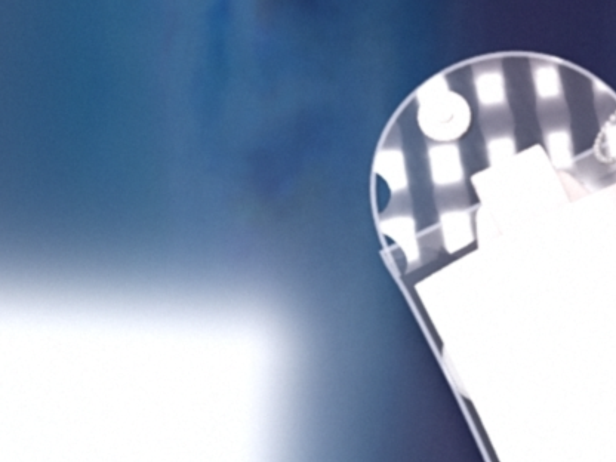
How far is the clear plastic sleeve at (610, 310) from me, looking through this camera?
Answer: 0.753 m
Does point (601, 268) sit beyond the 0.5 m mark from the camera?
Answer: yes
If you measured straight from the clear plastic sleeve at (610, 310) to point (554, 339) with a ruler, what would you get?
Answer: 0.013 m
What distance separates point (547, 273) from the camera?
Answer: 0.755 m
